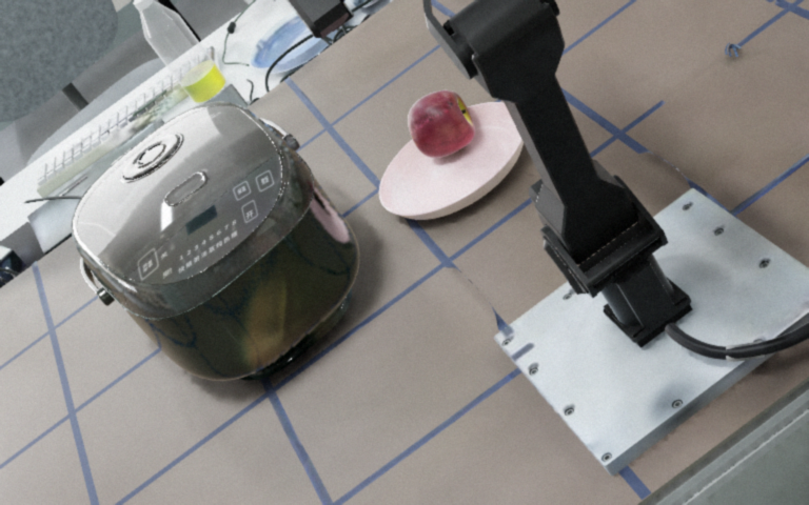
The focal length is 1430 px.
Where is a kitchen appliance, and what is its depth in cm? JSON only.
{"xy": [178, 247], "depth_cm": 150.3}
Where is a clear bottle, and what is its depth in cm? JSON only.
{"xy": [163, 39], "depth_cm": 246.1}
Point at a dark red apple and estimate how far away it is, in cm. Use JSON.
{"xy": [437, 117], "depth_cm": 169.3}
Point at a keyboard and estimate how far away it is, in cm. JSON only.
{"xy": [60, 174], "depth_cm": 259.1}
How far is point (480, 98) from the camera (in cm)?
182.7
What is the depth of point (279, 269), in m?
1.50
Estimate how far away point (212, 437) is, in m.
1.57
